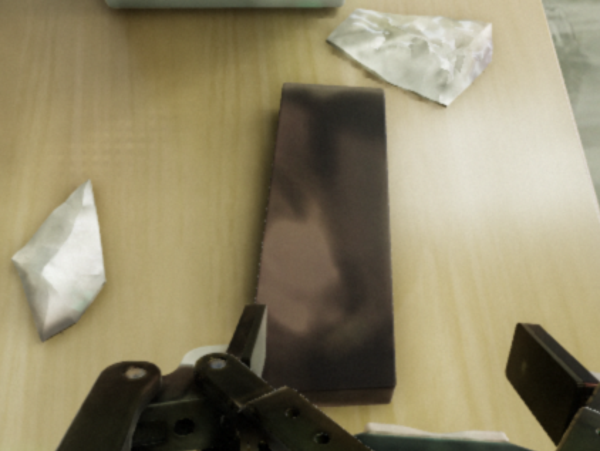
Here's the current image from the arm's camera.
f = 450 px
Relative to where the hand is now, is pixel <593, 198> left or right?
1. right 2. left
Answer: 1. right
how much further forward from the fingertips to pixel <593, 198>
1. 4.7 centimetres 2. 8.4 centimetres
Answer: 2. 8.4 centimetres
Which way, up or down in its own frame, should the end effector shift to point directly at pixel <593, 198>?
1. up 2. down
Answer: 1. up
